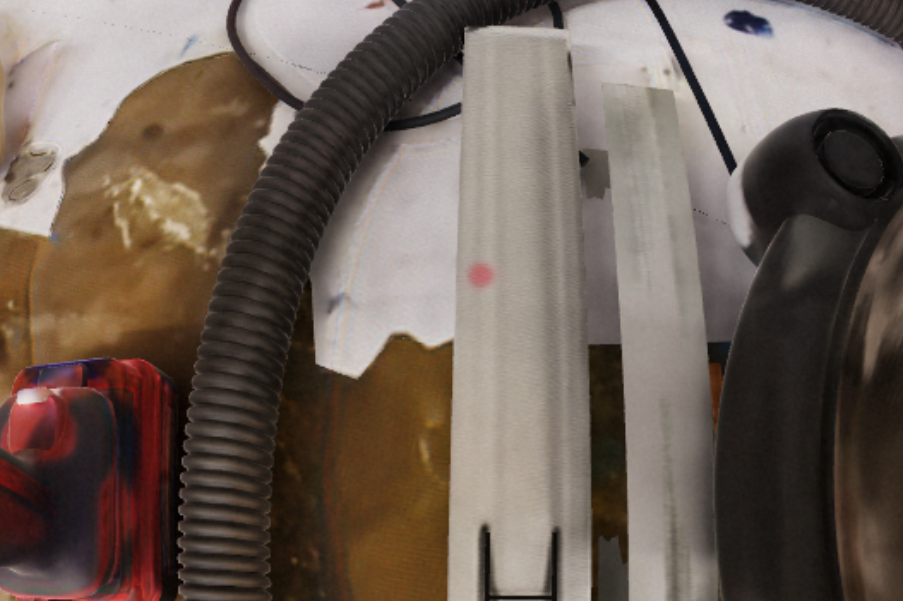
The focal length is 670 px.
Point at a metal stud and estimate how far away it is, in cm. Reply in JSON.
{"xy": [514, 156], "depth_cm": 26.8}
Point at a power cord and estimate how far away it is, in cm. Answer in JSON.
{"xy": [275, 86], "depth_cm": 33.6}
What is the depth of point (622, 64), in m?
0.348
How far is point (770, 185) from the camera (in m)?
0.252
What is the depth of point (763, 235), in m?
0.267
